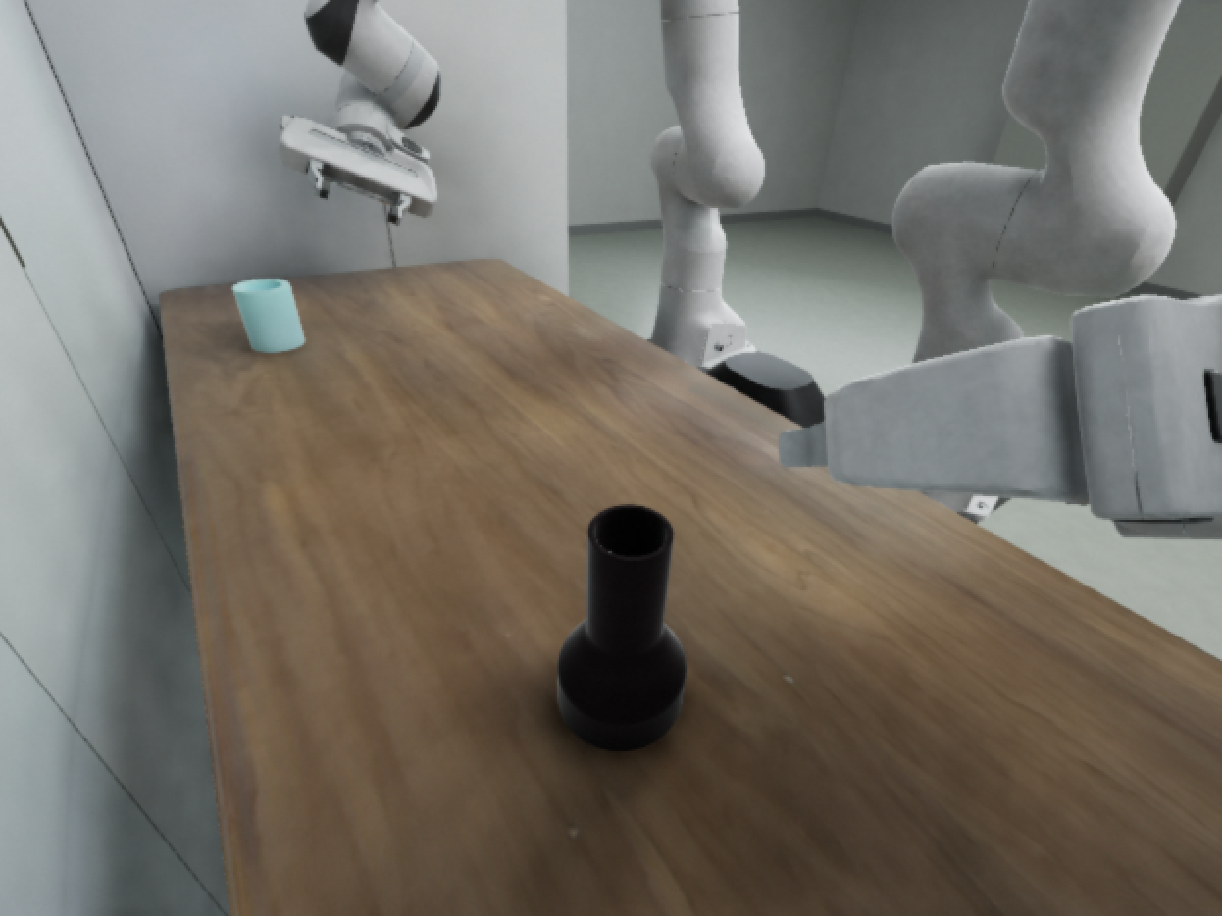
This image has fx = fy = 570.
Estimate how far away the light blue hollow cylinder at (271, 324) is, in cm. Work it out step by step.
True size ≈ 10.0 cm
Edge pixels: (259, 278), (279, 351)
Apparent size = √((279 − 259)² + (351 − 278)²) = 76 px
Depth = focal length × true size ÷ apparent size = 570 × 10.0 ÷ 76 = 75.0 cm
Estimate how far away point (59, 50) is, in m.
0.756
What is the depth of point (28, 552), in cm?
41.7
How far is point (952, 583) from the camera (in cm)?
46.7
